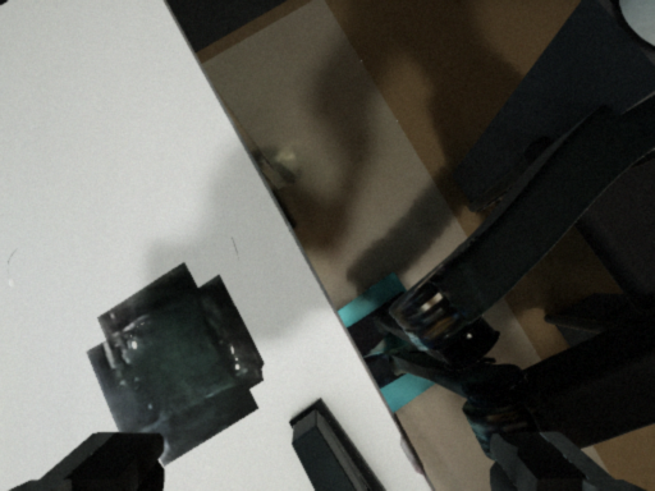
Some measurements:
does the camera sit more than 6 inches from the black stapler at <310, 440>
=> Yes
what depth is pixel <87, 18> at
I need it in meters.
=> About 0.366 meters
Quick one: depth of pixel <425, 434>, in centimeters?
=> About 95.4 centimeters
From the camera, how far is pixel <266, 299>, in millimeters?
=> About 303 millimeters
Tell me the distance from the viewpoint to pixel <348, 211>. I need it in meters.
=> About 1.062 meters
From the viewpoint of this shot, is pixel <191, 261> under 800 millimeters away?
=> Yes
